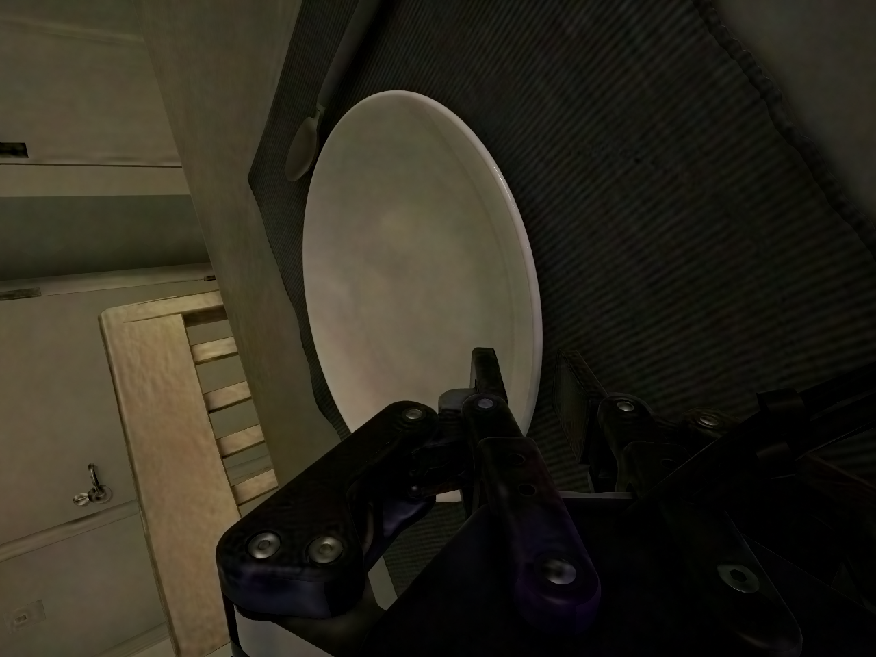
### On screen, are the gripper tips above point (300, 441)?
yes

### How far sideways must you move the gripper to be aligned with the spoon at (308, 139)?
left: 11.5 centimeters

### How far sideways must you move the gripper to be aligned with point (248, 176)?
left: 19.2 centimeters

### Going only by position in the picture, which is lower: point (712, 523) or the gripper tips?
point (712, 523)

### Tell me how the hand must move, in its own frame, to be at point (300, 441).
left: 15.8 centimeters, down: 18.7 centimeters, forward: 23.8 centimeters

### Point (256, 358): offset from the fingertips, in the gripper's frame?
left: 22.3 centimeters, down: 14.1 centimeters, forward: 32.4 centimeters

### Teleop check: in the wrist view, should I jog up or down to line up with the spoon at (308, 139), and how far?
up: 7.8 centimeters

